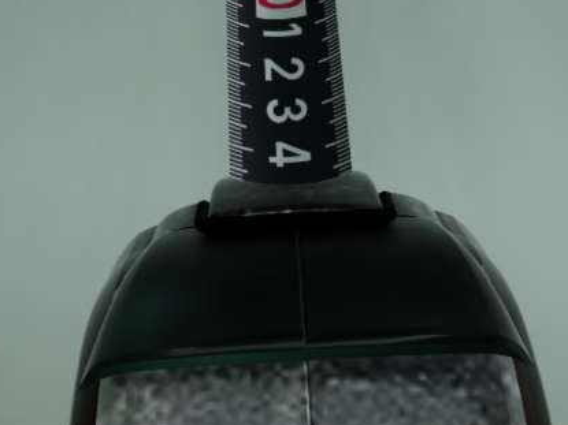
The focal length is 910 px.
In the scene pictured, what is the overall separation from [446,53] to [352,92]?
32 millimetres

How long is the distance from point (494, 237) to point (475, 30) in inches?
2.59

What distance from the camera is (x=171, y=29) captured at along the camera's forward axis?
28.1 cm

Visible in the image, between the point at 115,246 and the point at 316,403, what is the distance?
0.650 ft

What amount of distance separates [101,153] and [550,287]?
0.450ft

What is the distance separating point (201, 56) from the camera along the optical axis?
27.8cm

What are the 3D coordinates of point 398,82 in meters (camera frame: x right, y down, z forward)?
(0.035, -0.040, 0.276)

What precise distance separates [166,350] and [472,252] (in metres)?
0.03

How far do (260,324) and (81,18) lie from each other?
0.23 metres

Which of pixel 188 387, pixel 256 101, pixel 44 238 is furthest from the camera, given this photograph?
pixel 44 238

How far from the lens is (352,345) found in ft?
0.24

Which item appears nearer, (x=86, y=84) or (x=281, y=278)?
(x=281, y=278)

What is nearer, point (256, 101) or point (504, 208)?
point (256, 101)

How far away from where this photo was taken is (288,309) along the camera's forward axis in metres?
0.08

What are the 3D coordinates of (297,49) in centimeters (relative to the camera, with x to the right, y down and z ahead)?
(0.3, -3.3, 18.3)

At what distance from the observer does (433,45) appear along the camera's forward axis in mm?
279

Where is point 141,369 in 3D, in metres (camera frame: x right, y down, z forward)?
(-0.012, 0.013, 0.075)

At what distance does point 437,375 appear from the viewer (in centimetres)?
7.4

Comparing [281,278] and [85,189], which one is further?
[85,189]

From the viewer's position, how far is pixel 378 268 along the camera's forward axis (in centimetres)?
8.0

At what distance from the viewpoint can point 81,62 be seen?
0.912 ft

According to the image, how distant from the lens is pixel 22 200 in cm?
26.7

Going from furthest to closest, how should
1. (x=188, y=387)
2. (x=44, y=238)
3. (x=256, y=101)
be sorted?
(x=44, y=238), (x=256, y=101), (x=188, y=387)
